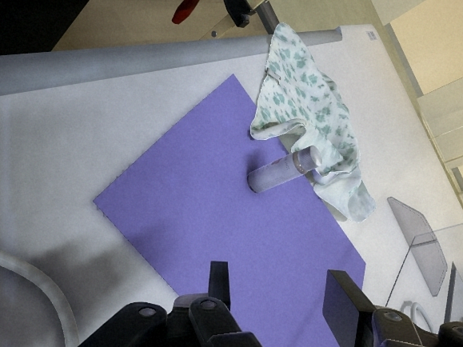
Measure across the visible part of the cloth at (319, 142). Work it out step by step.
True span ≈ 24.8 cm
Edge pixels: (264, 72), (373, 211)
Span in pixels = sqrt((373 - 264)^2 + (211 - 72)^2) = 177 px
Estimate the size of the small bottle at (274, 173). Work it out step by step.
True span ≈ 7.9 cm
Edge pixels: (248, 186), (319, 153)
Span in pixels = sqrt((319 - 248)^2 + (186 - 153)^2) = 78 px
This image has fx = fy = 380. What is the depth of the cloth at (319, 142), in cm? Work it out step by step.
Distance = focal length * true span / span in pixels = 380 * 24.8 / 177 = 53.2 cm
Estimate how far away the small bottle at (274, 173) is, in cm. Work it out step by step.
Distance = focal length * true span / span in pixels = 380 * 7.9 / 78 = 38.5 cm
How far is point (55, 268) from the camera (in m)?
0.232
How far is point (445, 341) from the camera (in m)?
0.113
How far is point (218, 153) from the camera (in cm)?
37.9
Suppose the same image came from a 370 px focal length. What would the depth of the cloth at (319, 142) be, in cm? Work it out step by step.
Distance = focal length * true span / span in pixels = 370 * 24.8 / 177 = 51.8 cm
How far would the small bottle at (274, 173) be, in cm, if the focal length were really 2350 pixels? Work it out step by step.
Distance = focal length * true span / span in pixels = 2350 * 7.9 / 78 = 238.0 cm
